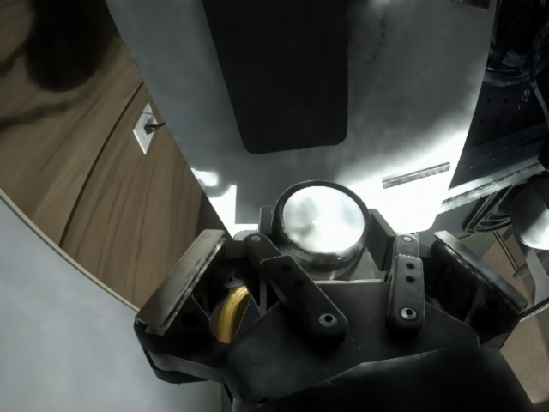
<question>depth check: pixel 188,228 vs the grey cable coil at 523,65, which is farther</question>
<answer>pixel 188,228</answer>
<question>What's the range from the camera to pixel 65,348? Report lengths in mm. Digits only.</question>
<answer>290</answer>
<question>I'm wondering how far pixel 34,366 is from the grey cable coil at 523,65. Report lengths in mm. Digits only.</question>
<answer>607</answer>
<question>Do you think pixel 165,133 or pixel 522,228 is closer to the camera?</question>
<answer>pixel 522,228</answer>
